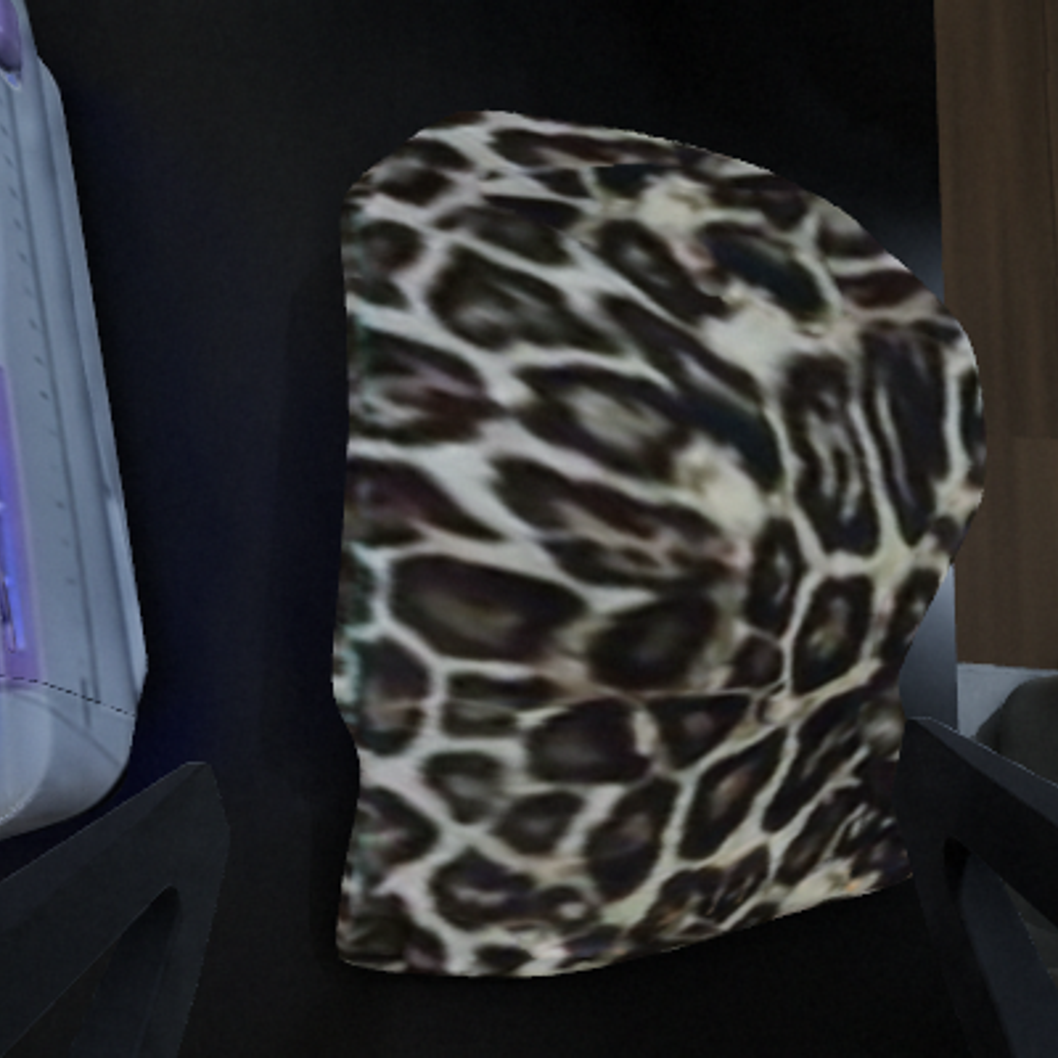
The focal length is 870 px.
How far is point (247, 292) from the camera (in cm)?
29.0
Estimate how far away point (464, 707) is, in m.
0.210
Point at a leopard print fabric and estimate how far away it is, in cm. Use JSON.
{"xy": [569, 638], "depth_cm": 20.4}
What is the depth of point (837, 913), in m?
0.248
